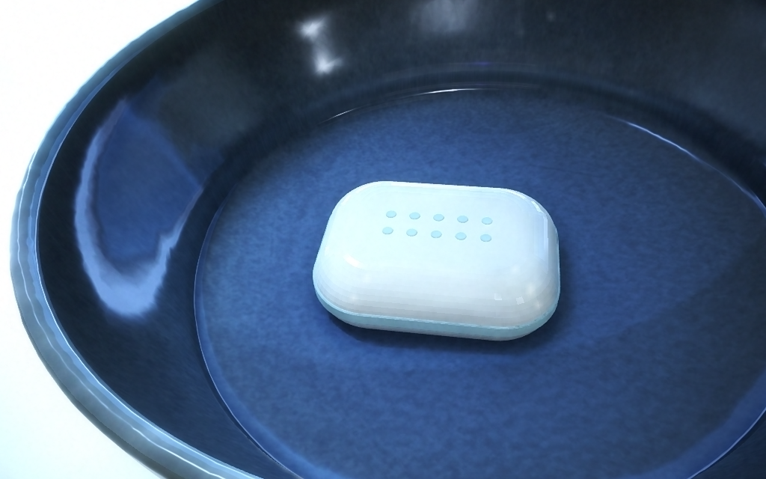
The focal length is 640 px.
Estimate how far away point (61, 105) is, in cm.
26.2
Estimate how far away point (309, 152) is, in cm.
20.2
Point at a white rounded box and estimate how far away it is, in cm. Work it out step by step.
Pixel: (381, 259)
Endpoints: (318, 253), (559, 268)
Span in pixels = sqrt((559 - 318)**2 + (268 - 253)**2) = 241 px
Real span ~ 5.8 cm
Depth = focal length * real span / span in pixels = 640 * 5.8 / 241 = 15.4 cm
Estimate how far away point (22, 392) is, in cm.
16.5
